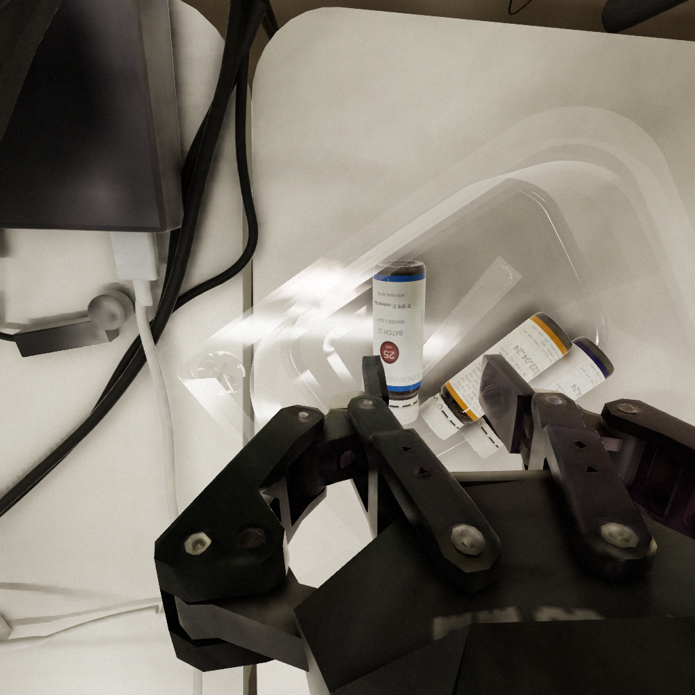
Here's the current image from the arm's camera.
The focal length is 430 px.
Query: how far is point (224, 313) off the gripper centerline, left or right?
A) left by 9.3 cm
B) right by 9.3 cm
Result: A
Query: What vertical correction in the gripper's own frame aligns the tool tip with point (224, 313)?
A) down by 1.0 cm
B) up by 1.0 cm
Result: B
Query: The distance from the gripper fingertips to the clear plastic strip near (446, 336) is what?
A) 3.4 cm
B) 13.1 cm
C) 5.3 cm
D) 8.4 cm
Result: C
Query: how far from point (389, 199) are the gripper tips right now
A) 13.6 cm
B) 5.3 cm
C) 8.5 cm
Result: C
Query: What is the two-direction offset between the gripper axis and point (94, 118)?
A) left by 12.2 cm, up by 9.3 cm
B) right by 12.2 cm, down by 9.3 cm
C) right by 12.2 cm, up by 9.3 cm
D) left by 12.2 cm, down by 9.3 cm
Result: A
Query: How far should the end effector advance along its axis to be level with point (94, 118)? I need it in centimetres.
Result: 1.7 cm
